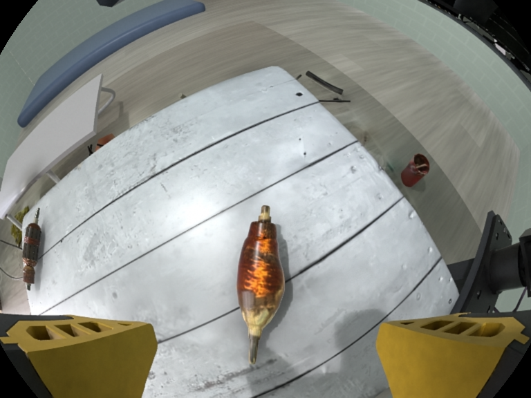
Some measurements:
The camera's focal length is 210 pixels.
Is my end effector aligned on pixel 271,232 inside 1 cm?
no
How far left/right must the TCP travel to sit in line with the copper wound motor armature at pixel 35,238 (centimeters)? No need to be exact. Use signs: + is right.
-38
Where does pixel 469,310 lie vertically with respect to the gripper's line of approach, according to the wrist camera (centimeters)? No need to be exact. Positive means down.
8
How much reach is still needed along the approach axis to get level with the copper wound motor armature at pixel 35,238 (centimeters)? No need to be exact.
12
